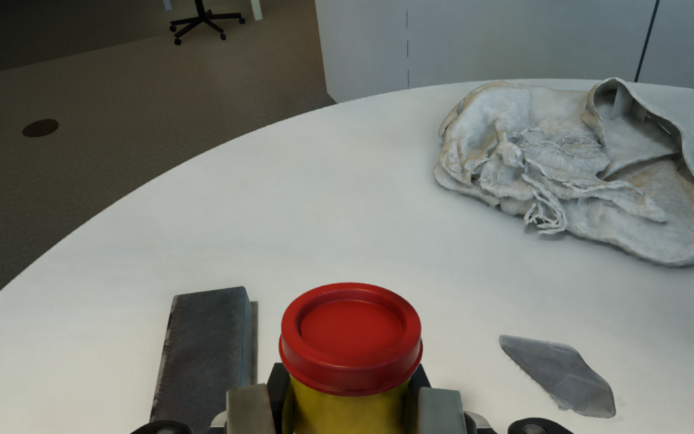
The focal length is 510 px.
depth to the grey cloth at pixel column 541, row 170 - 0.383 m.
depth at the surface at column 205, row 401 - 0.284 m.
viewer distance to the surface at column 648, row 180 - 0.422 m.
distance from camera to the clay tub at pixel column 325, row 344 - 0.148 m.
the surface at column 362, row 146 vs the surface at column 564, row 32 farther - The surface at column 564, row 32.
